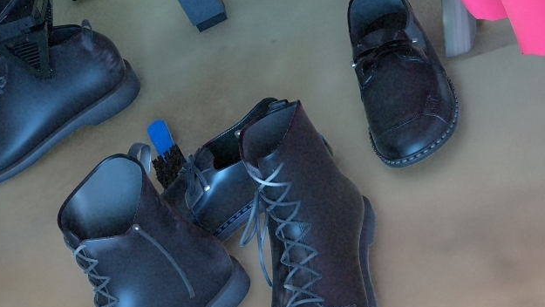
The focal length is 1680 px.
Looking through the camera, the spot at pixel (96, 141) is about 1.98 metres away.
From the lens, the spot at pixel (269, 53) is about 1.95 metres away.
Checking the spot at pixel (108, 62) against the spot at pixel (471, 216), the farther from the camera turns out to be the spot at pixel (108, 62).
